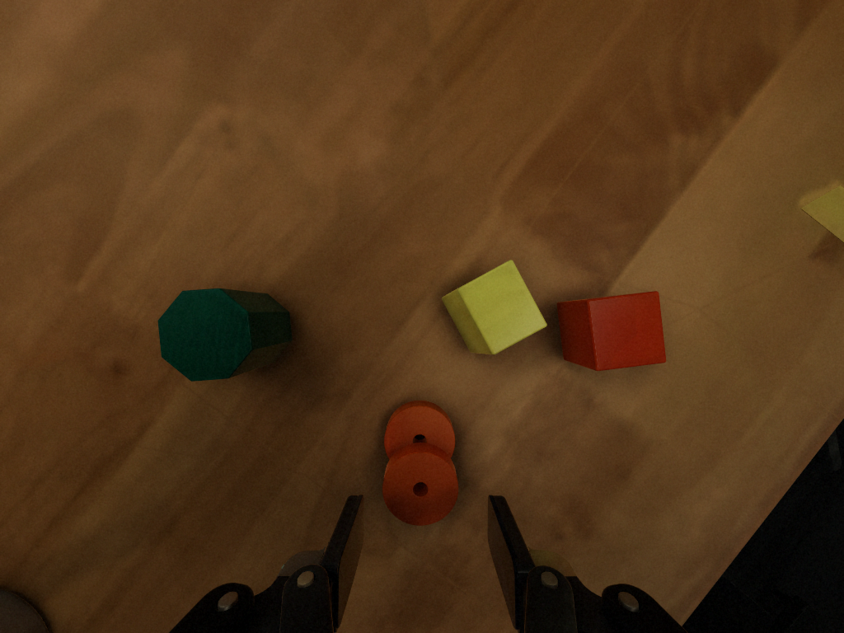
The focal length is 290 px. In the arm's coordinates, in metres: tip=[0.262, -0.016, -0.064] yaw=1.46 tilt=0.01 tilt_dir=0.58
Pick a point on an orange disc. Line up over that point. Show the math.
Orange disc: pixel (405, 486)
Where the gripper would land: (425, 500)
Error right in the image ≈ -0.009 m
Error up in the image ≈ 0.007 m
Image right, in the arm's axes = (cos(yaw), sin(yaw)) = (cos(1.46), sin(1.46)) = (0.111, 0.994)
Image up, in the arm's axes = (-sin(yaw), cos(yaw)) = (-0.994, 0.111)
Move = error right × image right + error up × image up = -0.009 × (0.111, 0.994) + 0.007 × (-0.994, 0.111) = (-0.008, -0.008) m
Goal = tip + move = (0.262, -0.016) + (-0.008, -0.008) = (0.254, -0.024) m
Length of the move = √((-0.008)² + (-0.008)²) = 0.011 m
Lined up before moving (within 0.02 m)? 0.011 < 0.02, so yes
